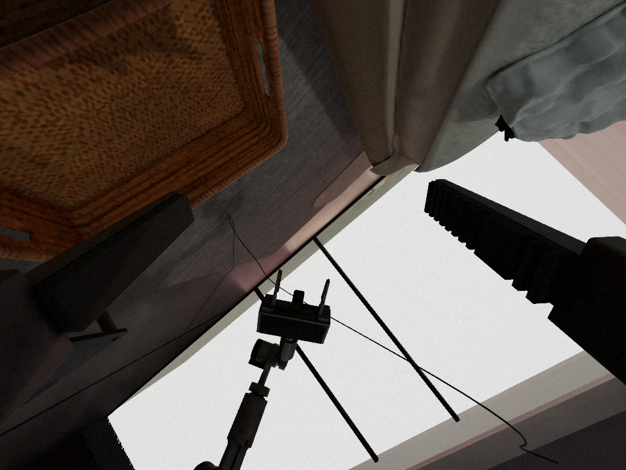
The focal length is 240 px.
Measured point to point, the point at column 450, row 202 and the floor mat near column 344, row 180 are 1.890 m apart.
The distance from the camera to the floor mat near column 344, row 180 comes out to 1.908 m.
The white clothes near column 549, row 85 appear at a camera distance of 0.308 m.
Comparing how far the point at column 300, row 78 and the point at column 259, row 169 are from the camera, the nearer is the point at column 300, row 78.
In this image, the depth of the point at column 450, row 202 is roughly 0.079 m.
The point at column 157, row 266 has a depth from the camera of 1.104 m.
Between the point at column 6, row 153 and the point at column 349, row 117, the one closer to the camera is the point at column 6, row 153.
